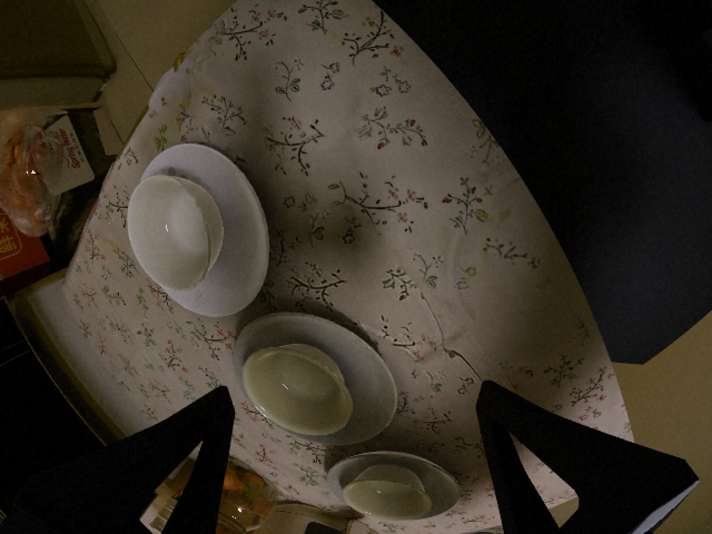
Which object has the greater depth, the white bowl located at (195, 227) or the spot at pixel (83, 211)?
A: the white bowl located at (195, 227)
B: the spot at pixel (83, 211)
B
Please compute the straight-line distance between the white bowl located at (195, 227) and the cream bowl located at (289, 398).
A: 8.0 inches
B: 23.1 inches
C: 13.6 inches
A
I'm checking: the cream bowl located at (289, 398) further than 6 inches from the camera?
A: Yes
B: No
A
